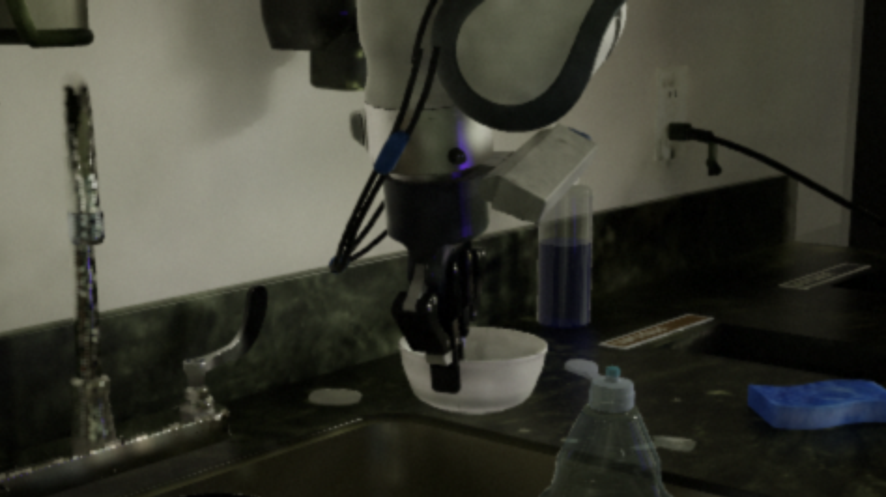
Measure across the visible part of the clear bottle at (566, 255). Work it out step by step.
True span ~ 5.7 cm
Edge pixels: (538, 255), (592, 256)
Span in the image = sqrt((592 - 538)**2 + (256 - 255)**2) = 54 px
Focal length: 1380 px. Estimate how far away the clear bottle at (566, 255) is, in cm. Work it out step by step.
Distance = focal length * true span / span in the image = 1380 * 5.7 / 54 = 145.7 cm
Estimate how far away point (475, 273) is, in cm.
105.5
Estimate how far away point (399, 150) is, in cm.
82.0
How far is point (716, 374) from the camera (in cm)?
129.3
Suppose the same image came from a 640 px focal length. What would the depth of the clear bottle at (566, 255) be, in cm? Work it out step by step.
Distance = focal length * true span / span in the image = 640 * 5.7 / 54 = 67.6 cm
